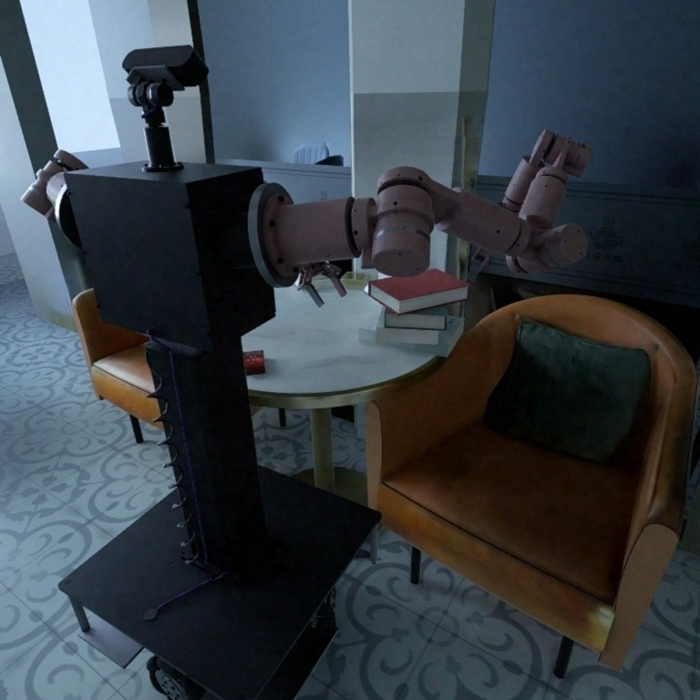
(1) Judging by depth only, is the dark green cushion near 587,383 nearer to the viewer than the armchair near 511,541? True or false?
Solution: false
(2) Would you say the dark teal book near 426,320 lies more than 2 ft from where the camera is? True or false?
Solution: true
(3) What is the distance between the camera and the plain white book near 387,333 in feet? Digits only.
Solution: 4.3
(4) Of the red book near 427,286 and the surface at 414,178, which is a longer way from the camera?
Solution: red book near 427,286
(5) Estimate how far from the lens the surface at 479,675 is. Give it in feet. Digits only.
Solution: 4.3
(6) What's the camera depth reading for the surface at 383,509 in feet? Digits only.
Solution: 4.6
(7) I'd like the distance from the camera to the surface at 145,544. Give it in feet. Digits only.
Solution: 4.3
